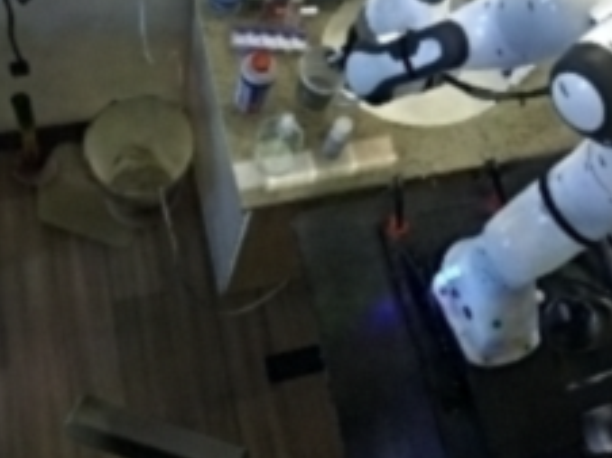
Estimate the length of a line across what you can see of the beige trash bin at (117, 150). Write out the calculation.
Actual size ≈ 25.5 cm
Edges: (86, 161), (192, 161)
Apparent size = 192 - 86 = 106 px
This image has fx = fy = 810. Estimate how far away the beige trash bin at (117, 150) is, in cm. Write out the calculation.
Depth = focal length · actual size / apparent size = 810 · 25.5 / 106 = 194.9 cm
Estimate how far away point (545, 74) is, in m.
1.734
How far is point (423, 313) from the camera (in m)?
1.400
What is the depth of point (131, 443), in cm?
75.7
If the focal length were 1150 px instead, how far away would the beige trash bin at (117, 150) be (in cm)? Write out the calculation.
Depth = focal length · actual size / apparent size = 1150 · 25.5 / 106 = 276.7 cm
